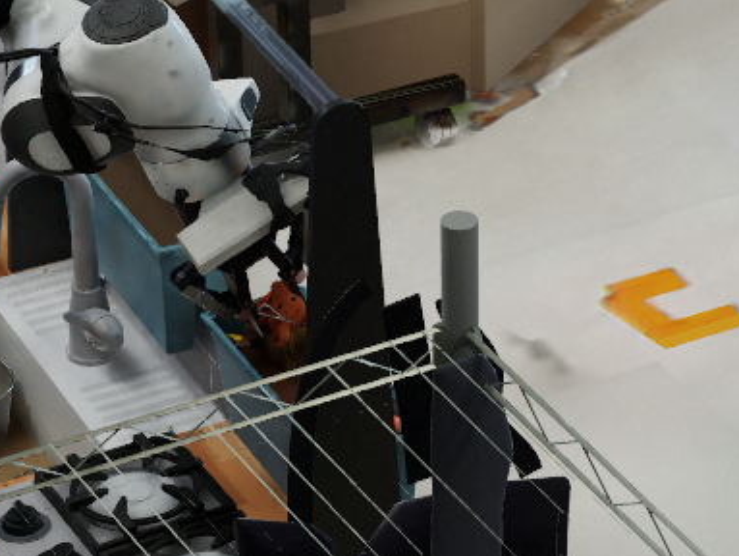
Pick the nearer of the spot at column 732, row 163 and the dark orange plush toy at column 288, row 311.
The dark orange plush toy at column 288, row 311.
Pick the nearer of the spot at column 597, row 429 and the spot at column 211, row 441.
The spot at column 211, row 441.
Tell me how far into the scene the spot at column 97, row 138 sits, measured from the camera. (in meters)
4.17 m.
From this vantage point, how far off is the spot at column 234, row 477 in meters?
4.54 m.
What's the depth of the spot at column 236, row 132 in this frame in meters?
4.20 m.
